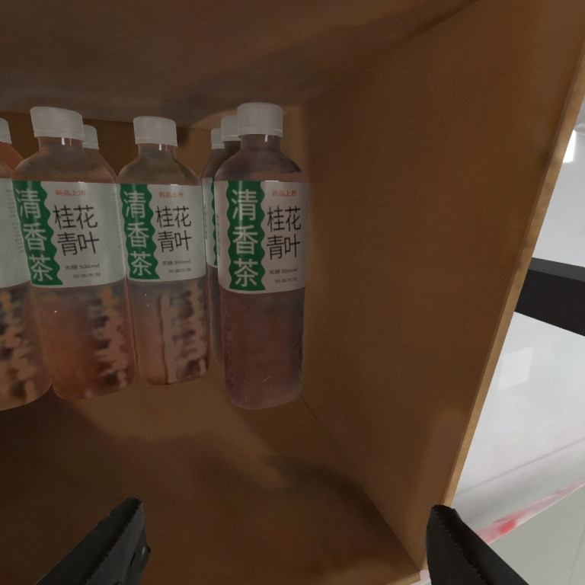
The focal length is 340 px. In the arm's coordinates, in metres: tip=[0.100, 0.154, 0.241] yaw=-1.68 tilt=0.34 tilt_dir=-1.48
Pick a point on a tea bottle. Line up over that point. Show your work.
Tea bottle: pixel (86, 364)
Where the gripper would land: (199, 289)
Error right in the image ≈ -0.082 m
Error up in the image ≈ -0.051 m
Image right, in the arm's axes = (cos(yaw), sin(yaw)) = (cos(-1.68), sin(-1.68)) = (-0.109, -0.994)
Image up, in the arm's axes = (-sin(yaw), cos(yaw)) = (0.994, -0.109)
Move = error right * image right + error up * image up = -0.082 * (-0.109, -0.994) + (-0.051) * (0.994, -0.109) = (-0.042, 0.087) m
Target = tip + move = (0.100, 0.154) + (-0.042, 0.087) = (0.058, 0.241) m
Length of the move = sqrt((-0.042)^2 + 0.087^2) = 0.097 m
Lined up already (within 0.02 m)? 0.097 >= 0.02, so no
